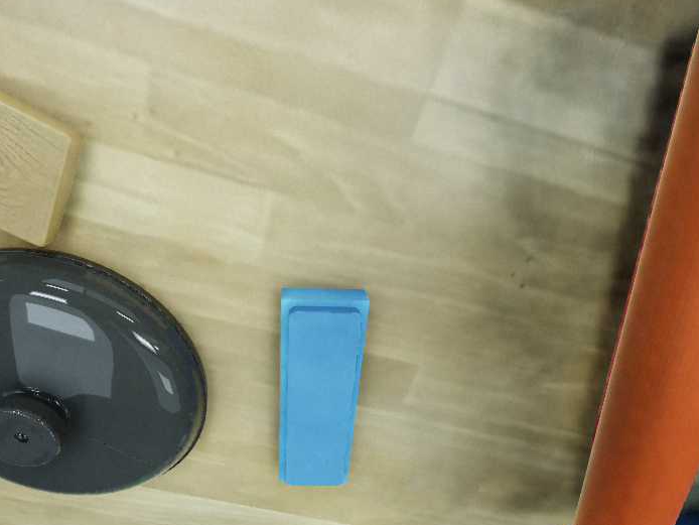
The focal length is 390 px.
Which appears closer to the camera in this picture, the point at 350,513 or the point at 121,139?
the point at 121,139

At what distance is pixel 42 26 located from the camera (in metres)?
0.106

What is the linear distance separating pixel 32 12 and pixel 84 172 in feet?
0.143

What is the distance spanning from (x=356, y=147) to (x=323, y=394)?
0.091m

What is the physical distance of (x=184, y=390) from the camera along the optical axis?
0.143 m

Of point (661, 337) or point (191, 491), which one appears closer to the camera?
point (661, 337)

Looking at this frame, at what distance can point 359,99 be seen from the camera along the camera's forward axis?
0.126 metres

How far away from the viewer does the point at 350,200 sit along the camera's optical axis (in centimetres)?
13.8

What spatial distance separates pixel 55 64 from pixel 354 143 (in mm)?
92

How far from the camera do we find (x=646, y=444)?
4.02 inches

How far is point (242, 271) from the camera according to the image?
0.464 ft

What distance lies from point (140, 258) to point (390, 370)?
10.9cm

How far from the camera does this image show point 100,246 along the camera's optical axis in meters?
0.130

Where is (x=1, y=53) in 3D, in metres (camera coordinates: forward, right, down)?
(0.106, -0.102, -0.061)

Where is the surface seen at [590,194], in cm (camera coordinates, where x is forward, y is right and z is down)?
(14.9, 7.8, -2.1)

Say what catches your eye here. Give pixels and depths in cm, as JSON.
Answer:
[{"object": "black pot lid", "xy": [73, 348], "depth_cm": 12.5}, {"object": "blue block", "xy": [335, 316], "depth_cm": 13.8}]

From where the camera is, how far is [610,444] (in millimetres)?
109

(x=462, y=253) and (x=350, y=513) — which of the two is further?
(x=350, y=513)
